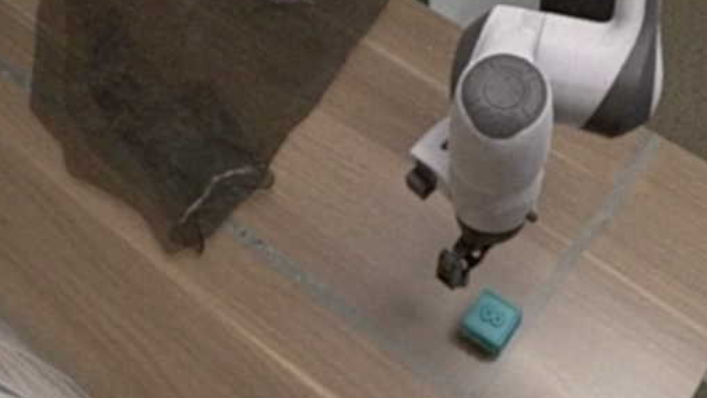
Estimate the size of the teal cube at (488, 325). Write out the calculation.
True size ≈ 6.8 cm
Edge pixels: (477, 344), (506, 300)
Size in the image = √((506 - 477)² + (344 - 300)²) = 53 px
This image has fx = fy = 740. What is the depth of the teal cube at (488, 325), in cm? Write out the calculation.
Depth = focal length × true size / size in the image = 740 × 6.8 / 53 = 94.9 cm
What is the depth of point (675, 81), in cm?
214.6
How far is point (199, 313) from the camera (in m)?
0.962
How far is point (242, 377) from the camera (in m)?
0.922
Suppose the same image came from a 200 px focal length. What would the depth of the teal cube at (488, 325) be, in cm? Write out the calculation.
Depth = focal length × true size / size in the image = 200 × 6.8 / 53 = 25.7 cm
